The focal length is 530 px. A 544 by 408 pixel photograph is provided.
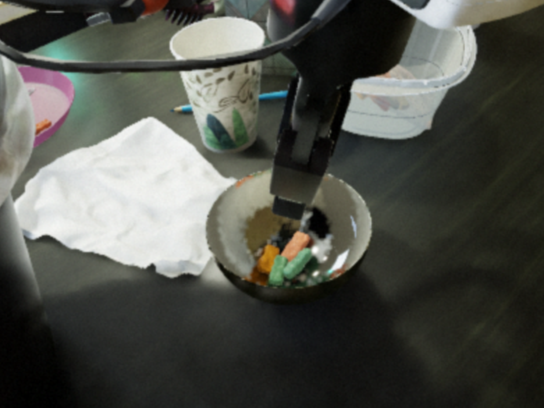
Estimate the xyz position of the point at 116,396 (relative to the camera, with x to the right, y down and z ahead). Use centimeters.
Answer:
(-10.9, 13.4, 36.5)

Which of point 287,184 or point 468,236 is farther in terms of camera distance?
point 468,236

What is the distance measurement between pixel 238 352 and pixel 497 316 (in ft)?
0.628

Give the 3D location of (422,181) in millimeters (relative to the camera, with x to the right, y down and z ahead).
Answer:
(140, -21, 505)

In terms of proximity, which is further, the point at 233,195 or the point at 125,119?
the point at 125,119

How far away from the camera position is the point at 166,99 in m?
0.630

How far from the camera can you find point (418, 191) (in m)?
0.496

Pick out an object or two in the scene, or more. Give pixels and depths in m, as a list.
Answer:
- small shiny metal bowl [344, 229]: 0.431 m
- crumpled white tissue [93, 195]: 0.502 m

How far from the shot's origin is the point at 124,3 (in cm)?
19.7

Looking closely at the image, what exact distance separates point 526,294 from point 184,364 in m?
0.261

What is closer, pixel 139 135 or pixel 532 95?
pixel 139 135

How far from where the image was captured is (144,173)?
1.700ft

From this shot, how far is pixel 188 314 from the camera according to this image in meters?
0.411

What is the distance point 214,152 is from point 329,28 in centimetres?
31.9

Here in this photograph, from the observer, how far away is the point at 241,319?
0.405 meters

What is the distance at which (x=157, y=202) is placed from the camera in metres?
0.482

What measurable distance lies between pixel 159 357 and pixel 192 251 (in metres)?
0.097

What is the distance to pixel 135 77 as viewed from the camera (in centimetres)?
67.1
